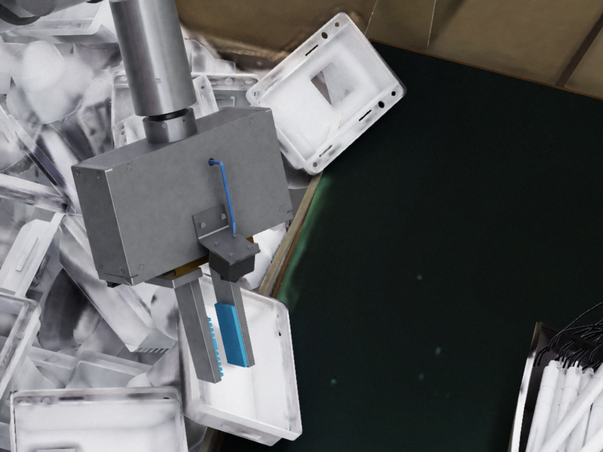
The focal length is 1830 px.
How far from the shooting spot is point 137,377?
1520 millimetres

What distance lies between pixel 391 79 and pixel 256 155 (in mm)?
429

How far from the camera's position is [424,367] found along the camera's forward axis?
1.510 metres

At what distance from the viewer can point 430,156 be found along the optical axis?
1.673 m

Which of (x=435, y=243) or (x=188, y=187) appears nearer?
(x=188, y=187)

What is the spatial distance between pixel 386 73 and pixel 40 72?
316 millimetres

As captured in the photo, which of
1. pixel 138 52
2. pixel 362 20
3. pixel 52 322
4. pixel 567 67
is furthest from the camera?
pixel 567 67

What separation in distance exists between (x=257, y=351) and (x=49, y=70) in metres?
0.358

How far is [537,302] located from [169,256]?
0.432m

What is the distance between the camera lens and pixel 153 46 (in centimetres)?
122.7

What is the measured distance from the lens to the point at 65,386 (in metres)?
1.539

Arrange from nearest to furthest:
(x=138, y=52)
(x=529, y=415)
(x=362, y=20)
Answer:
(x=138, y=52)
(x=529, y=415)
(x=362, y=20)

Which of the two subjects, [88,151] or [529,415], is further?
[88,151]

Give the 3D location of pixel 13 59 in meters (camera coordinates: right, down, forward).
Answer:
(-0.264, -0.153, 1.681)

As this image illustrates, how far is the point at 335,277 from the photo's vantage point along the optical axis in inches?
61.79

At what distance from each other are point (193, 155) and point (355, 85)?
18.96 inches

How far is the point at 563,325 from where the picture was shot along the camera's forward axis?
1548mm

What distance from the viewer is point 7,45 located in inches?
66.87

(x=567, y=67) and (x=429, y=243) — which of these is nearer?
(x=429, y=243)

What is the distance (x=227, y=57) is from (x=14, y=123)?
0.730 feet

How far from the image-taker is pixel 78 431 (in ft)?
4.732

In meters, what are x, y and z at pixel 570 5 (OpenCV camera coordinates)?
(0.277, -0.227, 1.884)

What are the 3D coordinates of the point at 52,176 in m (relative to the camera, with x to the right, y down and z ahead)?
(-0.220, -0.043, 1.620)
